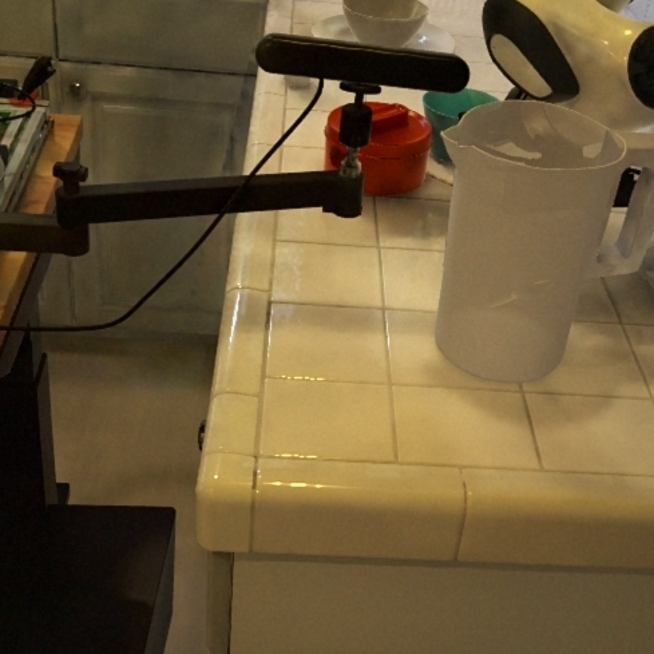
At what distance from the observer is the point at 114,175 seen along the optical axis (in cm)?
210.4

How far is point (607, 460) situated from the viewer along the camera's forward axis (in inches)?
31.66

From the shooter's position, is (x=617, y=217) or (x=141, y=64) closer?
(x=617, y=217)

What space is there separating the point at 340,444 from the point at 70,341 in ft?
5.71

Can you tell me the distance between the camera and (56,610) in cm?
137.3

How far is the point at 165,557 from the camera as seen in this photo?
1.46 meters

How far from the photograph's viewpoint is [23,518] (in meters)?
1.50

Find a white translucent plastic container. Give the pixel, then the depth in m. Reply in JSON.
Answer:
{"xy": [490, 317], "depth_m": 0.839}

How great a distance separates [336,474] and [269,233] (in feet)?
1.17

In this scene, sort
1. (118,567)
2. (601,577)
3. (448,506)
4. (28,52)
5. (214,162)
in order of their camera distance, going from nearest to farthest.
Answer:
(448,506)
(601,577)
(118,567)
(28,52)
(214,162)

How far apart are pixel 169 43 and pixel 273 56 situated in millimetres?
1207

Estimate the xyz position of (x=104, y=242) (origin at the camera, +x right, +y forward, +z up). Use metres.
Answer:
(-0.468, 2.197, 0.178)

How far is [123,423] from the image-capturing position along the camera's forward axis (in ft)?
7.24

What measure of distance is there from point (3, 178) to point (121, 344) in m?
1.18

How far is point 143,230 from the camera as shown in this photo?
2.18 meters

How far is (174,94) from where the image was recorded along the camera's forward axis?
2.01m

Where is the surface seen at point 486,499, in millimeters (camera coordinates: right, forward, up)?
(116, 759, -126)
